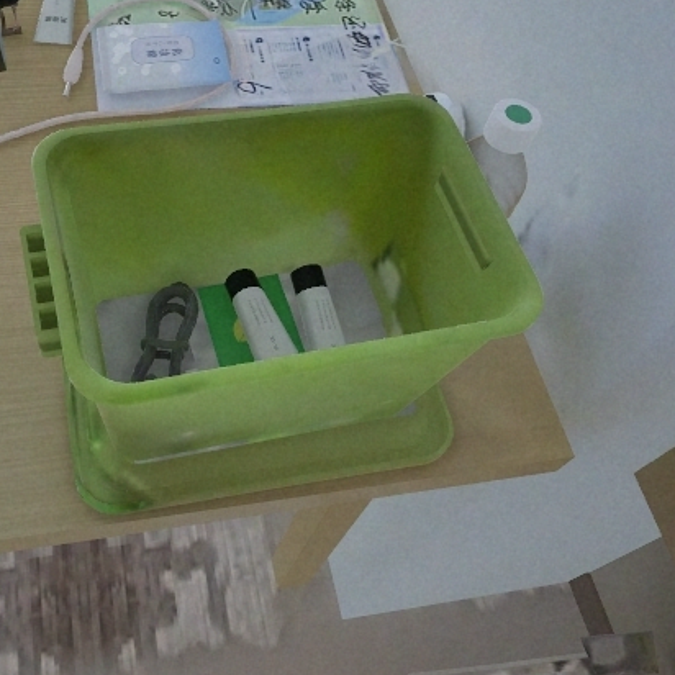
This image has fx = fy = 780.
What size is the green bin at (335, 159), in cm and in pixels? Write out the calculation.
Actual size ≈ 27.7 cm
Edge pixels: (31, 307), (511, 227)
Apparent size = √((511 - 31)² + (307 - 227)²) = 487 px
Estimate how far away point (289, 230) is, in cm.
57.8
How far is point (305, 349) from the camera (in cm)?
57.5
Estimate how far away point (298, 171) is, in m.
0.531
